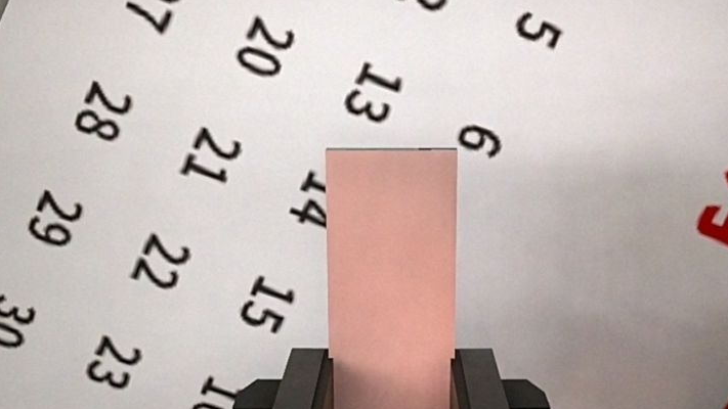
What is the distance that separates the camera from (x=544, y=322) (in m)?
0.215

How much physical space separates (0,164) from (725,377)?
0.159m

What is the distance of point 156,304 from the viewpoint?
0.715ft

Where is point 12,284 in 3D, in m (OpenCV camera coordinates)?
(-0.074, 0.017, 0.218)

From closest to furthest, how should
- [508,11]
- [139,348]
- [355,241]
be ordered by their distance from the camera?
[355,241] → [508,11] → [139,348]

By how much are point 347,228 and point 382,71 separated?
66 millimetres

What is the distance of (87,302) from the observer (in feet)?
0.717

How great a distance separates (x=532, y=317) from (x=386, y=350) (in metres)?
0.073

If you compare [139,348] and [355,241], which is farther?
[139,348]

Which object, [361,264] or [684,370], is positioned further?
[684,370]

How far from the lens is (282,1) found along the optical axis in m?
0.201

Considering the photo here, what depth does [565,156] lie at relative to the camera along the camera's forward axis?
206 mm

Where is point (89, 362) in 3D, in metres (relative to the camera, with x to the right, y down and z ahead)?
(-0.059, 0.034, 0.222)

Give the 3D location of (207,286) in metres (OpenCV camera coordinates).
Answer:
(-0.033, 0.017, 0.216)

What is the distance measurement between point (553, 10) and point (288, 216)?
68mm

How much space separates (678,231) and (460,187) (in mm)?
46

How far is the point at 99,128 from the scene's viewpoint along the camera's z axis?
209 mm

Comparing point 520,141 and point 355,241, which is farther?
point 520,141

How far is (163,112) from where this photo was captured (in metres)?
0.208

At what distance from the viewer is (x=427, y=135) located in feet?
0.677

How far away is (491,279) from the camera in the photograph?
0.700 ft

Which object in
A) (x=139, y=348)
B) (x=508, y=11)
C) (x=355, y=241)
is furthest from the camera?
(x=139, y=348)

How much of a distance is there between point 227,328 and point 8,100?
65 millimetres
